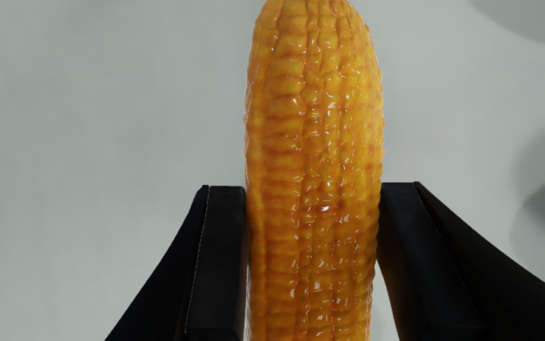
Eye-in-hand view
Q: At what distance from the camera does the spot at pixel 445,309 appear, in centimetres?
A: 5.9 centimetres.
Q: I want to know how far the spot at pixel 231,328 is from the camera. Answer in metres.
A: 0.058 metres.
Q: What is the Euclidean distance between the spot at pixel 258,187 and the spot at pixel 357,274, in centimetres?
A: 3.4 centimetres.
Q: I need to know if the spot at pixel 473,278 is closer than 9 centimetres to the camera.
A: Yes.
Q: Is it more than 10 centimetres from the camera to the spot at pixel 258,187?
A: No.
